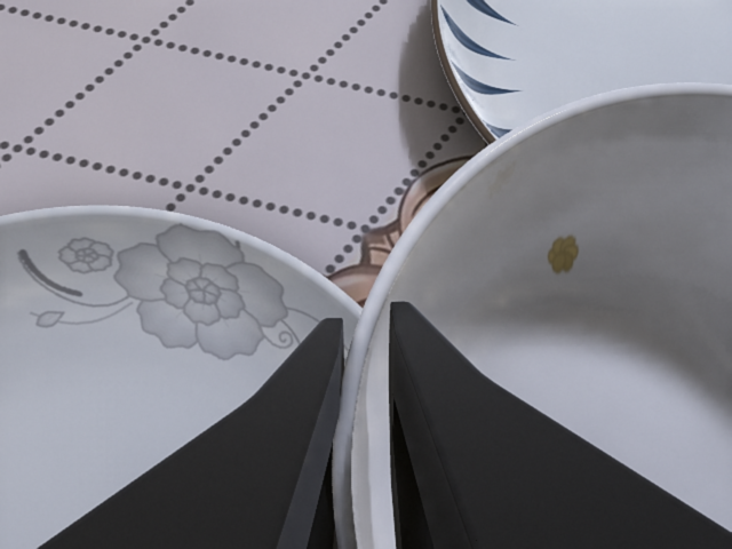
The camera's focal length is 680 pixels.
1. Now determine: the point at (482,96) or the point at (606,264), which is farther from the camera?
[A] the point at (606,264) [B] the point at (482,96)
B
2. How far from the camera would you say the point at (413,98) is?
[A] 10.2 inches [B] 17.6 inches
A
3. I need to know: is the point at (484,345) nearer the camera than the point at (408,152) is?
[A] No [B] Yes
B
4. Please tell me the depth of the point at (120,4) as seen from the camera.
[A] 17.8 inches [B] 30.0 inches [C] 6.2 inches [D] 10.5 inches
D
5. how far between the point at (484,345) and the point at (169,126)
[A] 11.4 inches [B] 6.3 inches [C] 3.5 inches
B
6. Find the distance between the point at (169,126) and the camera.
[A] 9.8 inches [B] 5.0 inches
A
